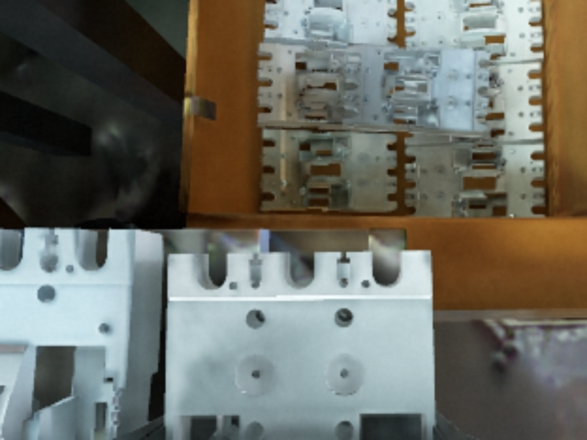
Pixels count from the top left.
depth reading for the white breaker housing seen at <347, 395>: 165 millimeters.
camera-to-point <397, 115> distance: 527 millimeters.
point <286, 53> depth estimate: 551 millimeters.
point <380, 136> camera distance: 561 millimeters.
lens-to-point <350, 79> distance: 521 millimeters.
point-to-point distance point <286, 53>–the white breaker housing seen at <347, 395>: 439 millimeters.
